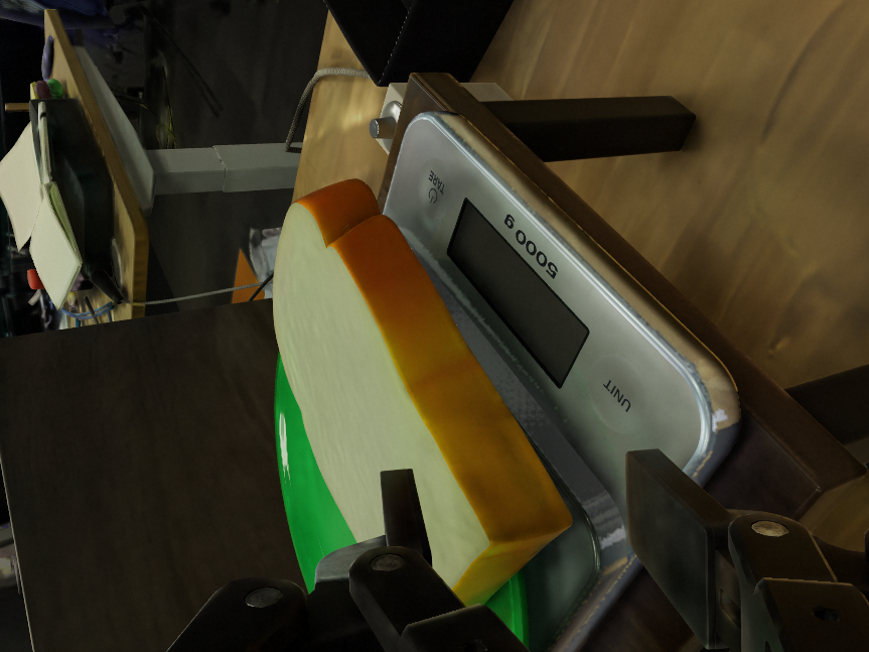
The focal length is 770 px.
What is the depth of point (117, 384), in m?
0.588
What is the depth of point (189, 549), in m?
0.496
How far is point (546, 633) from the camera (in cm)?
22.4
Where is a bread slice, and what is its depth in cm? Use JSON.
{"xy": [380, 384], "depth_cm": 21.0}
